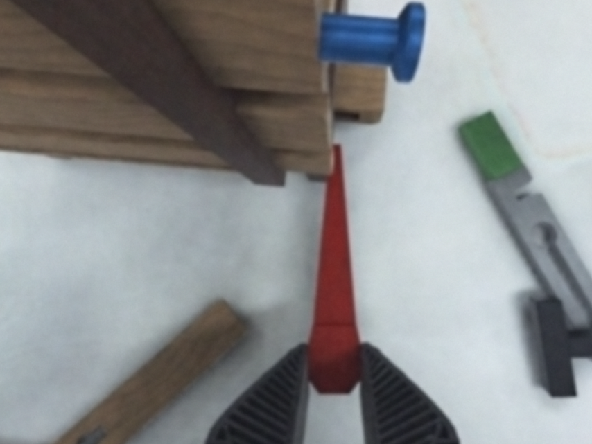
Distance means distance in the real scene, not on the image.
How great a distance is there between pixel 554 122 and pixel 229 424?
21.2 centimetres

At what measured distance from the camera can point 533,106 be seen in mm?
159

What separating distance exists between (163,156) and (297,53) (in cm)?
8.5

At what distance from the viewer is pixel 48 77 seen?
0.233 feet

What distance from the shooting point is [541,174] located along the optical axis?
15.5 centimetres

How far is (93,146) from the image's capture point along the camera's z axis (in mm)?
112

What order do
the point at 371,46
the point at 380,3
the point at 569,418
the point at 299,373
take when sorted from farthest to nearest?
the point at 380,3 → the point at 569,418 → the point at 299,373 → the point at 371,46

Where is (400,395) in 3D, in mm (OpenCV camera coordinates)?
(35, 56, 102)

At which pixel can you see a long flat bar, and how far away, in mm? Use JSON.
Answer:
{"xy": [491, 148], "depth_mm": 150}

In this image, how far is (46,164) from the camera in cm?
19.9

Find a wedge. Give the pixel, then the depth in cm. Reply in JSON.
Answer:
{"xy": [331, 357], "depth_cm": 12.8}

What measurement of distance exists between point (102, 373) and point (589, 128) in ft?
0.974

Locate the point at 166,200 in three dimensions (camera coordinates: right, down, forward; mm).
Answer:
(-69, -14, 186)

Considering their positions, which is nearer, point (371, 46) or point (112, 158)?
point (371, 46)

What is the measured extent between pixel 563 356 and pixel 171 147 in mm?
190

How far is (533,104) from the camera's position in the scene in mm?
159

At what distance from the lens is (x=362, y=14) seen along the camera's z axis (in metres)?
0.179

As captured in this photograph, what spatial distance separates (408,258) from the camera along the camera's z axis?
16.3 cm

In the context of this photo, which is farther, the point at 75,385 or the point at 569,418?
the point at 75,385
